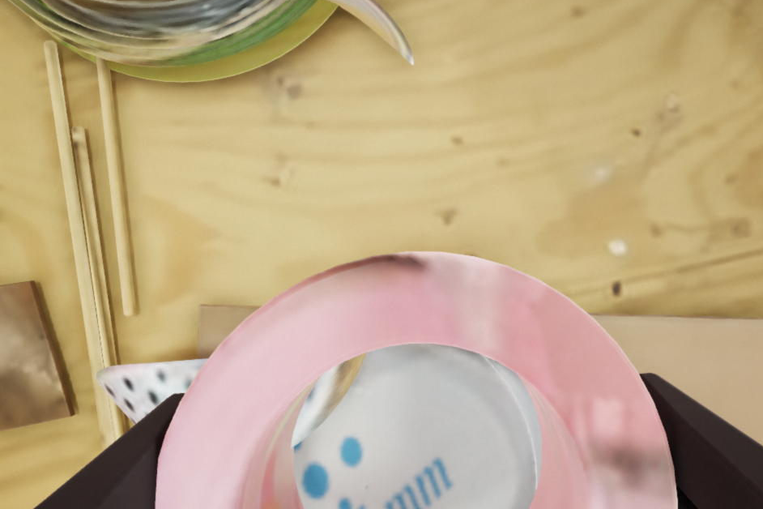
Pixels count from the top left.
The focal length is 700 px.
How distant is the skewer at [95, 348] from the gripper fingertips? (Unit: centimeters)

Around 9.9 cm

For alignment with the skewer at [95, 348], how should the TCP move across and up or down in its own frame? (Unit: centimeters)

Left by 7.6 cm, then down by 3.1 cm

